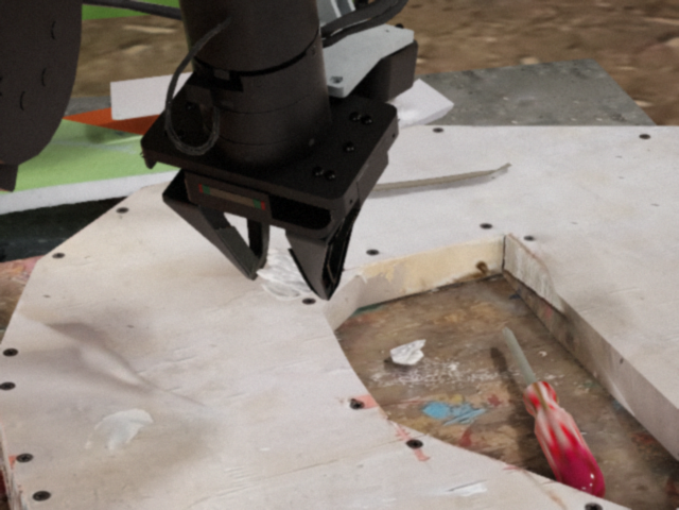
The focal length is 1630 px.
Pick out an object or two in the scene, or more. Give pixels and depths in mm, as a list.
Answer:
- red handled screwdriver (575, 462): 815 mm
- thin grey rod (397, 186): 1080 mm
- smaller white scrap (407, 353): 941 mm

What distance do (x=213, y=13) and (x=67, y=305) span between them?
0.34 metres

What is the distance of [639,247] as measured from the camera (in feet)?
3.30

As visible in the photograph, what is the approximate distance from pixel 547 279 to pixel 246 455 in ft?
0.82

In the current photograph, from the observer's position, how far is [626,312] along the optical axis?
3.056 ft

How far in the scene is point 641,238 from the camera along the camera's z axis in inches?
40.00

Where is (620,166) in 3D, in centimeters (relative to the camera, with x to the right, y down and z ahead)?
(19.2, -6.1, 111.5)

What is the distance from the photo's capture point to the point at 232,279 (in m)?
0.97

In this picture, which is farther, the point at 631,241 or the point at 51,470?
the point at 631,241

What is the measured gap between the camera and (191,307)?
3.086 ft

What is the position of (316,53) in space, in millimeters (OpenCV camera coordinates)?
(-10, -85, 687)

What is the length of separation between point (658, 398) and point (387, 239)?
0.745ft

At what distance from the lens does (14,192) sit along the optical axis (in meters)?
1.29

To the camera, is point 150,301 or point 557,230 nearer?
point 150,301

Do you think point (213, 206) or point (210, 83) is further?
point (213, 206)

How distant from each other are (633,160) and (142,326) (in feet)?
1.28

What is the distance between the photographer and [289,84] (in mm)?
681

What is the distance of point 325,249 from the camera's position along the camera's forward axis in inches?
28.33
